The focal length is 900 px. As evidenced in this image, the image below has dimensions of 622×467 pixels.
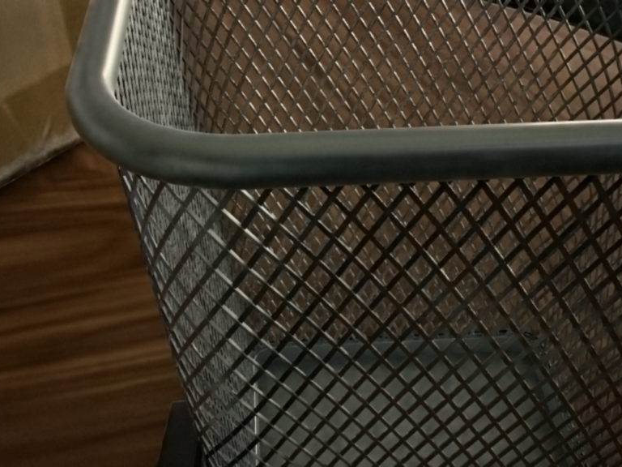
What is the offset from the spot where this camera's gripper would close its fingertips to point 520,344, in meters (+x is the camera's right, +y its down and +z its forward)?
(0.023, -0.006, 0.044)

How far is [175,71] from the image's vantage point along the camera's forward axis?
16.0cm

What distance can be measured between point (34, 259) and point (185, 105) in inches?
4.01

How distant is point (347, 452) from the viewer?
0.19m

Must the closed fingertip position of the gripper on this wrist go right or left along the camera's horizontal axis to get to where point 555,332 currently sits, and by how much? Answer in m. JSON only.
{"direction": "right", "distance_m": 0.028}

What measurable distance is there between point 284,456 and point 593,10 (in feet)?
0.36

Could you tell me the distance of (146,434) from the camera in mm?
198

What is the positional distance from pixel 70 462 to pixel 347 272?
0.07 m

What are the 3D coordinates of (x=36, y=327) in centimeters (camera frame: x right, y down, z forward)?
(-6.9, 2.4, 22.6)

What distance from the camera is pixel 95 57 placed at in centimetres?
9.8

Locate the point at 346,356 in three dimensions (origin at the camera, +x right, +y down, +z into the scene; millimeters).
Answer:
(4, 14, 106)

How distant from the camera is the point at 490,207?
93 millimetres

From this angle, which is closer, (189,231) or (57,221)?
(189,231)

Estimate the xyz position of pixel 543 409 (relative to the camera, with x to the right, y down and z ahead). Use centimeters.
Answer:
(2.9, 2.2, 11.5)

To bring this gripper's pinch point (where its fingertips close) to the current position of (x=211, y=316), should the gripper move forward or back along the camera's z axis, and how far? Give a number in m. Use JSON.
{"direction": "back", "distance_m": 0.068}

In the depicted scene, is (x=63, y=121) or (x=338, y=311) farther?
(x=63, y=121)

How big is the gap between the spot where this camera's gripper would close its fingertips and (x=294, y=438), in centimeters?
4.0

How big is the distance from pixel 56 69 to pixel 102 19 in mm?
178

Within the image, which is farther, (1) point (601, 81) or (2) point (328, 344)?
(1) point (601, 81)

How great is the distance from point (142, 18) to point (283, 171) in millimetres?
60

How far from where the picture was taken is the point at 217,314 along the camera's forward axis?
0.17 metres

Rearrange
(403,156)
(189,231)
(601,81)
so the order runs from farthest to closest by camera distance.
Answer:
1. (601,81)
2. (189,231)
3. (403,156)

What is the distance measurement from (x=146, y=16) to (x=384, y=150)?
6.9 centimetres

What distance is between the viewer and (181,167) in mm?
83

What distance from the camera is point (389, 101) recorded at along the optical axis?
0.18 metres

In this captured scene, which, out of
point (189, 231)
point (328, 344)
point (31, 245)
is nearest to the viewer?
point (189, 231)

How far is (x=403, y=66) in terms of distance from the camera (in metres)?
0.34
